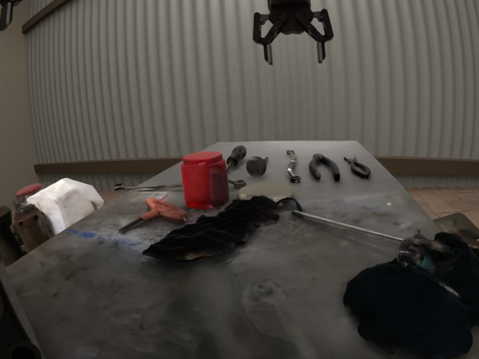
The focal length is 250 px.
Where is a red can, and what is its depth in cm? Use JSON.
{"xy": [200, 171], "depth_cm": 32.2}
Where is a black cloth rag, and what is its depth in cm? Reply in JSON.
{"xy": [185, 241], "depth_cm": 22.9}
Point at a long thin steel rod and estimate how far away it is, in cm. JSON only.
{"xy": [360, 231], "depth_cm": 23.1}
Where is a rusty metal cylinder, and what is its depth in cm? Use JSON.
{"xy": [31, 236], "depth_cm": 62.2}
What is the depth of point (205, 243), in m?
0.23
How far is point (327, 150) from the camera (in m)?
0.66
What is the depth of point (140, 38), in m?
1.17
